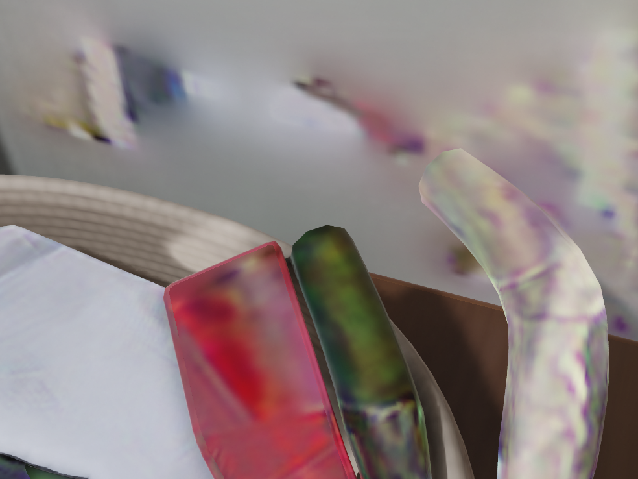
Query: Estimate, in the real 3D scene, the distance from the red elongated slab at (225, 340) to the spot at (98, 446). (Unit: cm) Tell me briefly.
Result: 4.8 cm
Query: Distance of the spot at (52, 436) from the lens in cm? Tell me briefly.
Result: Roughly 24.8 cm.
Query: Roughly how far is the spot at (291, 317) from the spot at (419, 360) in the actual scene in cm? Tell me briefly.
Result: Roughly 4.6 cm.
Query: Work out how far the red elongated slab at (225, 340) is from the camera's viewpoint. (Unit: cm) Tell me briefly.
Result: 25.8 cm.
Query: Compare the depth of the spot at (283, 243) and the spot at (291, 317); which is closer to the camera? Tell me briefly.
Result: The spot at (291, 317) is in front.
Query: i need the depth for the spot at (401, 441)
(Unit: cm) Tell me briefly.
Result: It's about 22.6 cm away.
